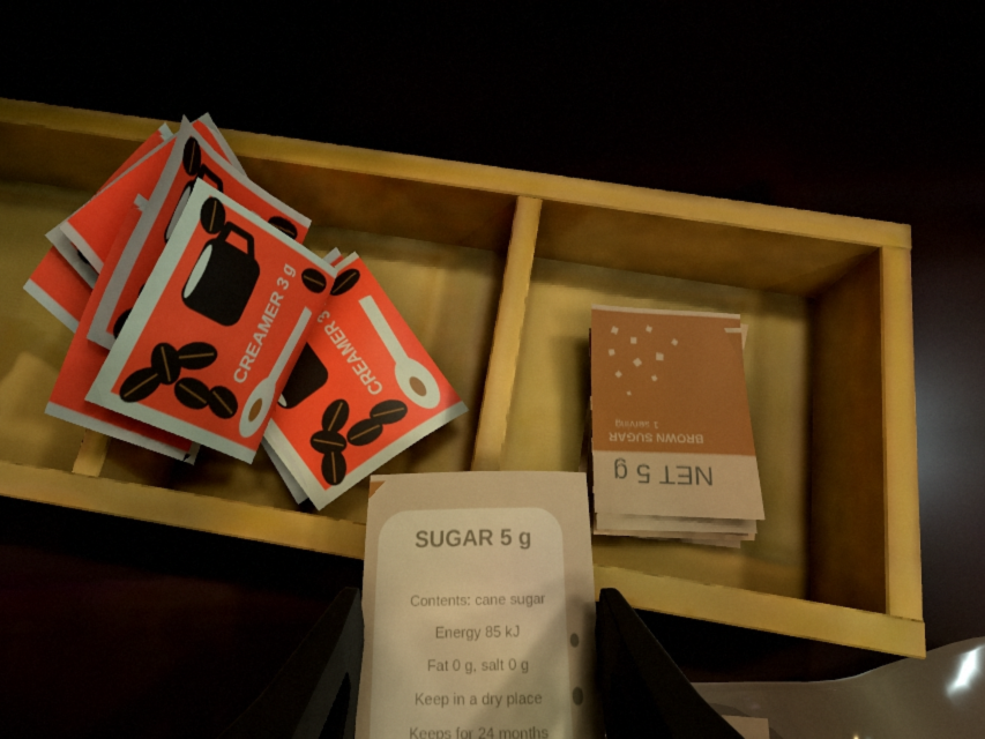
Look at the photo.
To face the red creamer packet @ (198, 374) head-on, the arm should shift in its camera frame up.
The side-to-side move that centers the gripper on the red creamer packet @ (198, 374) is 2.9 inches left.
